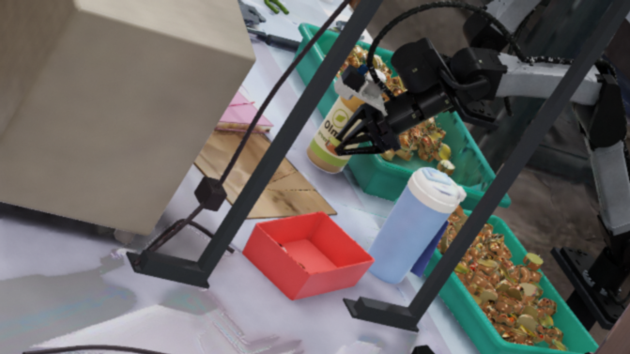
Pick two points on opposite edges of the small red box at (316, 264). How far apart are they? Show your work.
Physical span ≈ 16.2 cm
Opposite edges: (269, 220), (342, 289)
Span in the image = √((342 - 269)² + (289 - 220)²) = 100 px
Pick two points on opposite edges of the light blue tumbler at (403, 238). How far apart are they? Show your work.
Physical span ≈ 9.2 cm
Opposite edges: (382, 225), (431, 255)
Span in the image = √((431 - 382)² + (255 - 225)²) = 57 px
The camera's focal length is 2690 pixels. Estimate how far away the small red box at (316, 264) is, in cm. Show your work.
Depth = focal length · physical span / span in the image = 2690 · 16.2 / 100 = 435.8 cm
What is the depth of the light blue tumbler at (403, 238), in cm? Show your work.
Depth = focal length · physical span / span in the image = 2690 · 9.2 / 57 = 434.2 cm
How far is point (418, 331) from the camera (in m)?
4.195
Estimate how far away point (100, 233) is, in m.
3.905
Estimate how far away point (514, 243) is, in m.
4.522
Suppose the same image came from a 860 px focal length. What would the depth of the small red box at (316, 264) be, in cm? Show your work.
Depth = focal length · physical span / span in the image = 860 · 16.2 / 100 = 139.3 cm
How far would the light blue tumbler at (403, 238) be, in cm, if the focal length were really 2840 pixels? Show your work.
Depth = focal length · physical span / span in the image = 2840 · 9.2 / 57 = 458.4 cm
